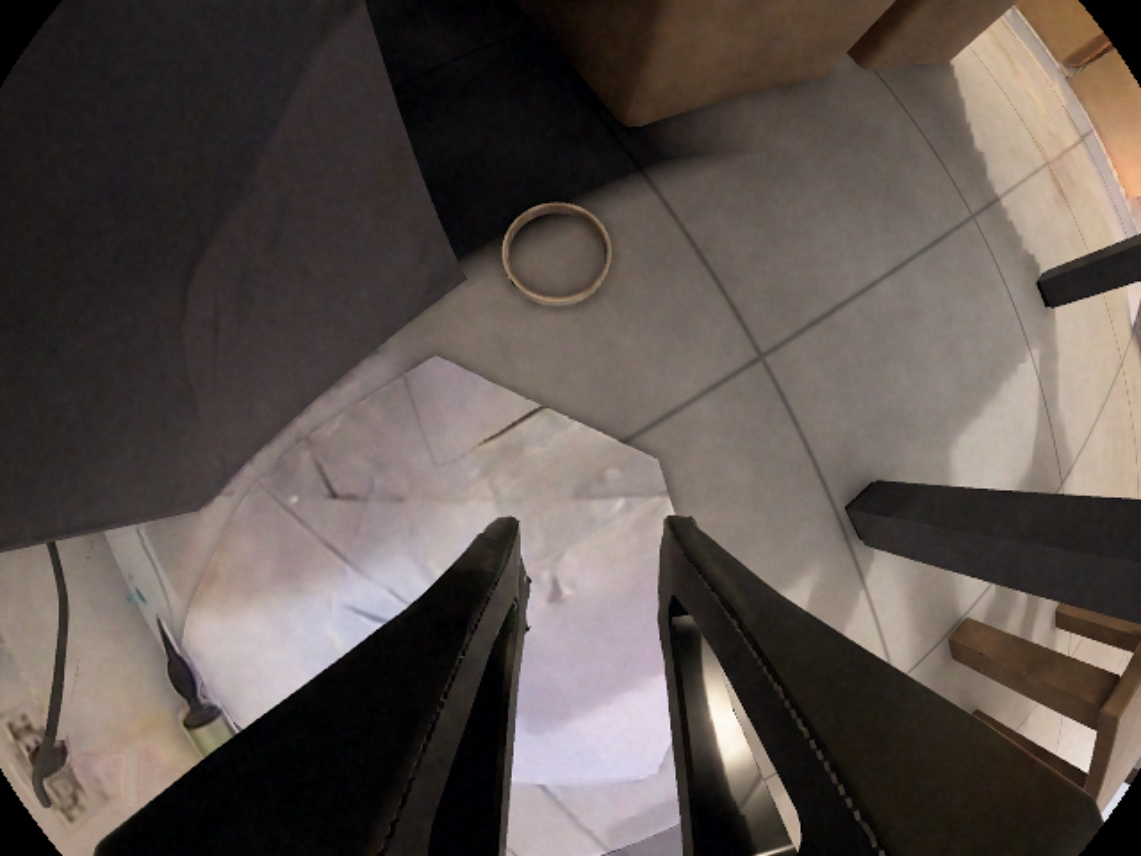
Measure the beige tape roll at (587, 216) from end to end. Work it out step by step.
Physical span ≈ 8.6 cm
Edge pixels: (502, 254), (611, 254)
Span in the image = 611 − 502 = 109 px
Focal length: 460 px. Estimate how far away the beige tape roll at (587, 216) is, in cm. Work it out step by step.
Distance = focal length × physical span ÷ span in the image = 460 × 8.6 ÷ 109 = 36.3 cm
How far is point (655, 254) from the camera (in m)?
0.359
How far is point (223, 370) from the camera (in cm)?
21.0
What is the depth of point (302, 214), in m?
0.158
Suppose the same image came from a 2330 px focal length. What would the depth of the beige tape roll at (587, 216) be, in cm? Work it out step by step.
Distance = focal length × physical span ÷ span in the image = 2330 × 8.6 ÷ 109 = 183.8 cm
